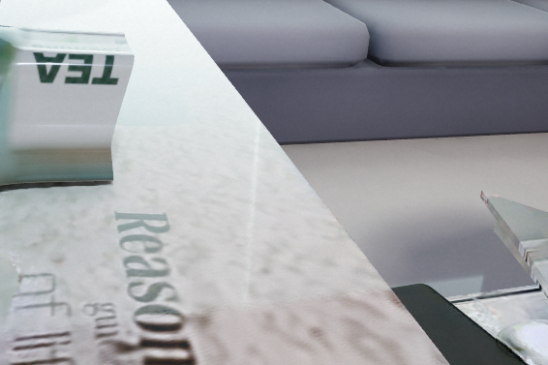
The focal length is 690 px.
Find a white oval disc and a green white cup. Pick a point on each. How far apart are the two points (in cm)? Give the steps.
White oval disc: at (529, 339), depth ~ 65.4 cm
Green white cup: at (55, 106), depth ~ 25.8 cm
Gap in the image plane ~ 39.6 cm
Depth gap = 65.4 - 25.8 = 39.6 cm
Total distance = sqrt(gap in the image plane**2 + depth gap**2) = sqrt(39.6**2 + 39.6**2) = 56.0 cm
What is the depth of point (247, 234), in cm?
25.9
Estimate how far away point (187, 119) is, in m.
0.368
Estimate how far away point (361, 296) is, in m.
0.227
